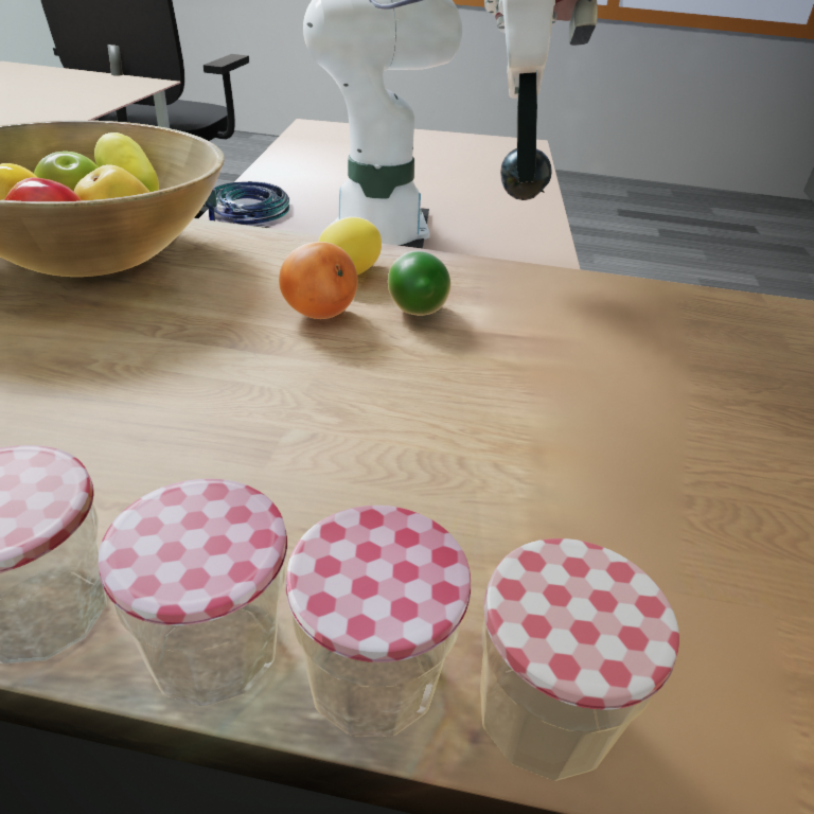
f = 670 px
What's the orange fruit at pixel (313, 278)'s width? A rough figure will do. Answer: 8 centimetres
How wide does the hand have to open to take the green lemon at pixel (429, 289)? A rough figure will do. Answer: 6 centimetres
